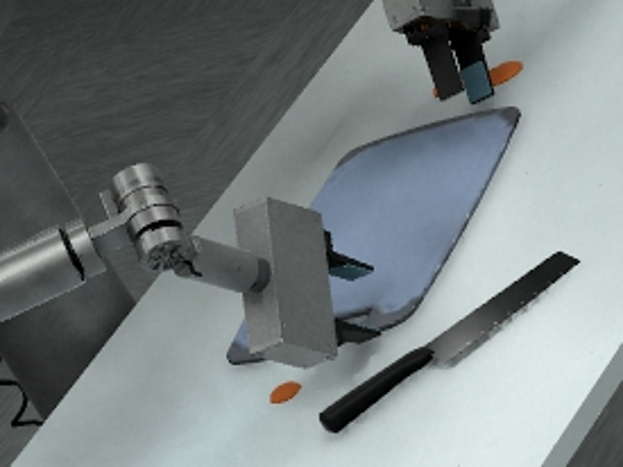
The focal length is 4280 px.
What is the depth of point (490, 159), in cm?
446.9
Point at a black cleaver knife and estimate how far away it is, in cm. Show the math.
Pixel: (451, 347)
Endpoints: (324, 427), (573, 258)
Span in pixels = sqrt((573 - 324)^2 + (427 - 258)^2) = 301 px
Physical span ≈ 30.2 cm
Distance = focal length * physical span / span in pixels = 4280 * 30.2 / 301 = 429.4 cm
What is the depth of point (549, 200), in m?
4.342
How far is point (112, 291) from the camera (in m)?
4.630
